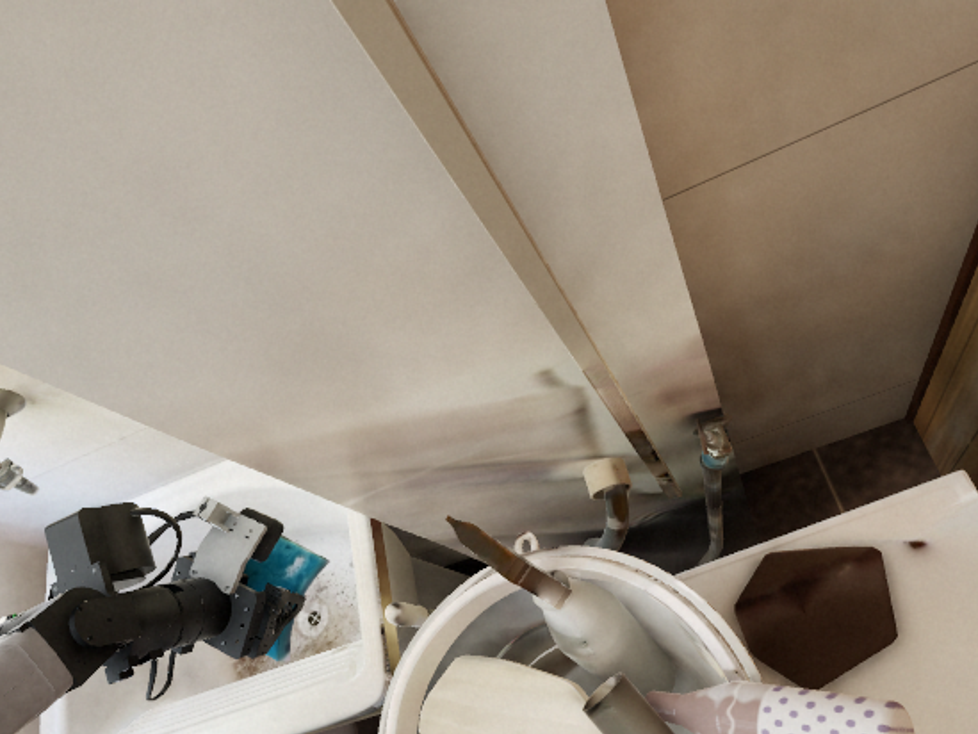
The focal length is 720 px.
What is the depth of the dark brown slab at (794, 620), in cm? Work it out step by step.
Physical span ≈ 14.3 cm
Opposite edges: (741, 631), (890, 602)
Apparent span = √((890 − 741)² + (631 − 602)²) = 152 px
Distance = focal length × physical span / apparent span = 720 × 14.3 / 152 = 67.7 cm
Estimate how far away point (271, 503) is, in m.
1.052
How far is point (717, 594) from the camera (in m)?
0.772
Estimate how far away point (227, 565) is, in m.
0.663
